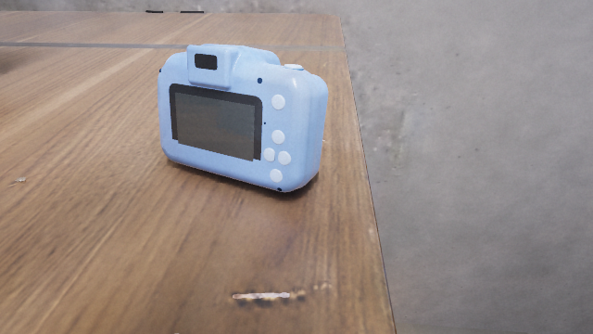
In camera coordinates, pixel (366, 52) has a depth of 59 centimeters.
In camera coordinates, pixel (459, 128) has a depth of 65 centimeters.
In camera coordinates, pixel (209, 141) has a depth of 15 centimeters.
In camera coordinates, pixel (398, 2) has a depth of 54 centimeters.
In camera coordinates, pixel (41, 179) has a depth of 17 centimeters.
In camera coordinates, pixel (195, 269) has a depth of 12 centimeters.
